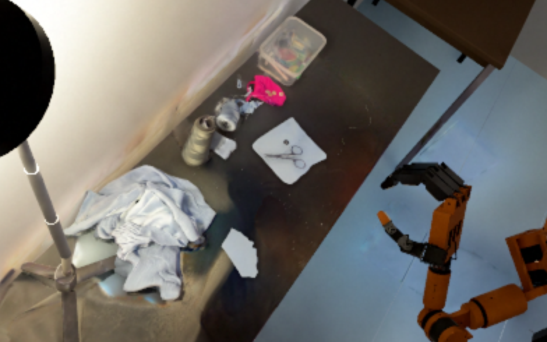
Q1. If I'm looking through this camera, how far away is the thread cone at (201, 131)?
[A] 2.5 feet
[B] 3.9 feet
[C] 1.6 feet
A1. B

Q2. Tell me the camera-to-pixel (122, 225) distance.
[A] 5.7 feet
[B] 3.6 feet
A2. B

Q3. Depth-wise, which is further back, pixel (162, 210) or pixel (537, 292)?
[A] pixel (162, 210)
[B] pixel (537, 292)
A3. B

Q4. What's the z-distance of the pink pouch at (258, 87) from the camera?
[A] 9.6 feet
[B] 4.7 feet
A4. B

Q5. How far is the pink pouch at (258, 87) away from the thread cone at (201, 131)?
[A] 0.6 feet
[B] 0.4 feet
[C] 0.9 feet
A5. C

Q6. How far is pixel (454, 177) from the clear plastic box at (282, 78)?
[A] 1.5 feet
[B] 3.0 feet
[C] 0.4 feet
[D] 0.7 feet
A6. A

